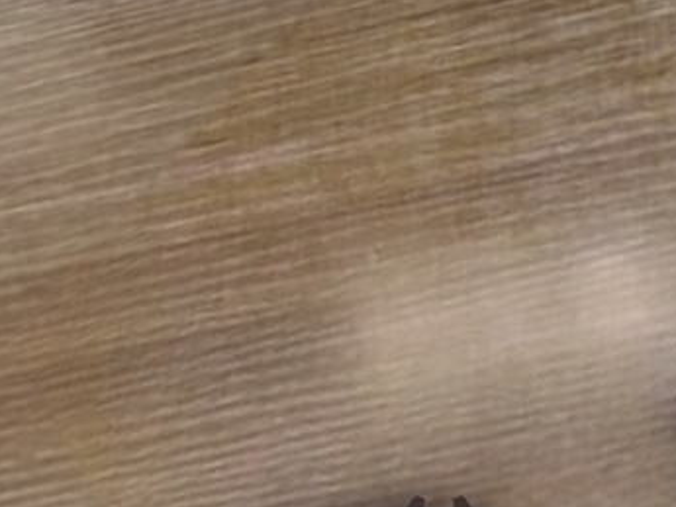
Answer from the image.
> Report the point-to-point distance between the surface at (492, 320) and the surface at (520, 40).
~7.6 cm.
> At what distance from the camera does the surface at (332, 351) appear?
~19.0 cm.
> I need the actual distance from the surface at (455, 83) to the surface at (142, 59), not the on-screen one.
~8.5 cm.
